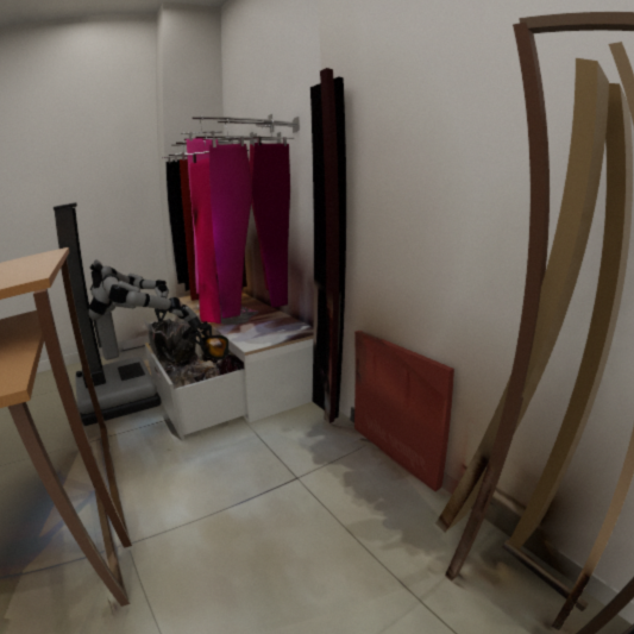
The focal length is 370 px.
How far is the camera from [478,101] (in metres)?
1.02

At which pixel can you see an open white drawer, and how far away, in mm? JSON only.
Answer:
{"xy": [211, 394], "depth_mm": 1737}

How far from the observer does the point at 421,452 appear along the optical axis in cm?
146.8

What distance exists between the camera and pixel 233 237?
1818mm

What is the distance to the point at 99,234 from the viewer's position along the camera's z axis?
2407 mm

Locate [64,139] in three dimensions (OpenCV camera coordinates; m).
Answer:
(-1.784, -1.377, 2.039)

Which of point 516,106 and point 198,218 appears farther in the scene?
point 198,218

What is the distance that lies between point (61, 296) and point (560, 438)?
3.07 m

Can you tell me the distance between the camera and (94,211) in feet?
7.67

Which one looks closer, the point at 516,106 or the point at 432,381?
the point at 516,106

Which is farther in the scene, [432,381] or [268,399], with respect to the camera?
[268,399]

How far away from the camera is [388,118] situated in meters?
1.35

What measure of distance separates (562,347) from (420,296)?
60.1 centimetres

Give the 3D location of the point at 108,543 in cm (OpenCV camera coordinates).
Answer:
(-74.8, 82.0, 100.3)

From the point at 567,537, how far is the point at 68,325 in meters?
3.31

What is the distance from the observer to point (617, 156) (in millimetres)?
592

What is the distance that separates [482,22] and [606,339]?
41.71 inches

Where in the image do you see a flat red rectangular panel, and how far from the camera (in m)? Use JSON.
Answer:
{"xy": [393, 372], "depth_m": 1.563}

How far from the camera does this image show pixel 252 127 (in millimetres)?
2214
